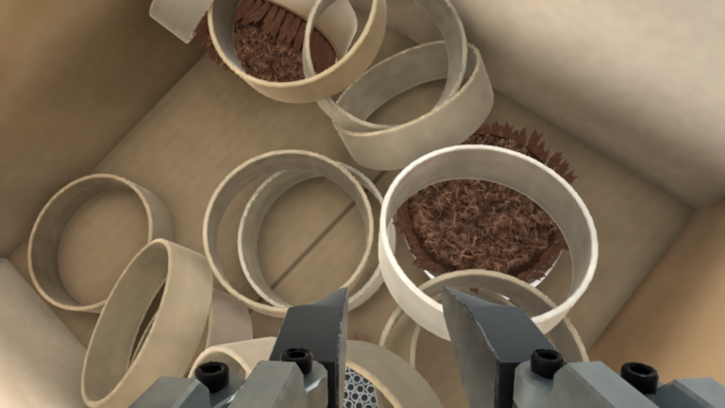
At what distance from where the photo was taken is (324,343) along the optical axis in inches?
3.79

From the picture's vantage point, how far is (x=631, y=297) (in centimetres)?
27.6

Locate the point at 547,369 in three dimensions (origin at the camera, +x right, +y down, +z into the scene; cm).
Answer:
(2.9, 2.6, 8.0)

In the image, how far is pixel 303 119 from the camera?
34.6cm

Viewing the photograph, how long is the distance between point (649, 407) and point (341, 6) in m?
0.277

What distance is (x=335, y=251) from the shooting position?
0.316 meters

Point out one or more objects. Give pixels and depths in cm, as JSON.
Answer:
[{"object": "ring", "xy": [519, 289], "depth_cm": 22.6}]

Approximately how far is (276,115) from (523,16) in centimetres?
17.5

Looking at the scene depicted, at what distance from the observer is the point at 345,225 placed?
0.320 meters

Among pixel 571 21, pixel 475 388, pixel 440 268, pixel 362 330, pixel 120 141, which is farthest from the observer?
pixel 120 141

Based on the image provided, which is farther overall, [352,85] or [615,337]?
[352,85]

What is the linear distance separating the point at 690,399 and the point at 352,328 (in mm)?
247

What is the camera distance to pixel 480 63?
0.264 metres

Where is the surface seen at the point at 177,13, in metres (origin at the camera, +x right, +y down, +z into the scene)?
(-0.095, -0.097, 0.259)

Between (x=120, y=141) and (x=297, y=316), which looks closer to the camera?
(x=297, y=316)

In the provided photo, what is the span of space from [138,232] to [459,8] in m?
0.251

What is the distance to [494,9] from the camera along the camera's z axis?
25.8 cm

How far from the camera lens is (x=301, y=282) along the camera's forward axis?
1.034 ft
